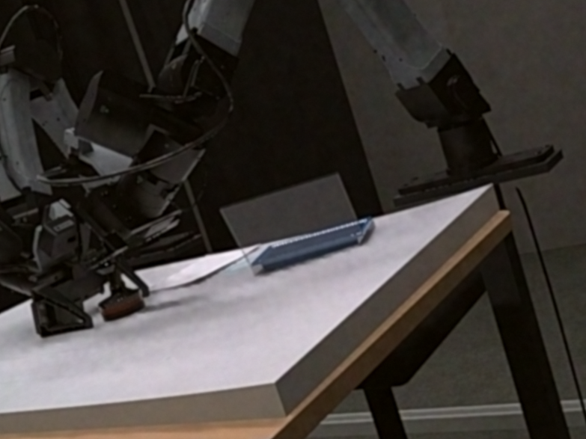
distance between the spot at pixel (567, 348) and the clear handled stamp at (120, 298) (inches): 25.2
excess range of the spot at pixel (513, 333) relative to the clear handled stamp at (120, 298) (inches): 5.9
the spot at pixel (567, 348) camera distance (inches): 44.7
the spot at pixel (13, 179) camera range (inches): 41.8
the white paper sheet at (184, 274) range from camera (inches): 41.9
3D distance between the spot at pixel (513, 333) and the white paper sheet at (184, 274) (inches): 17.7
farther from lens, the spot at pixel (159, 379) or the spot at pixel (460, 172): spot at pixel (460, 172)
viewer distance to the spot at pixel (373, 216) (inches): 107.5
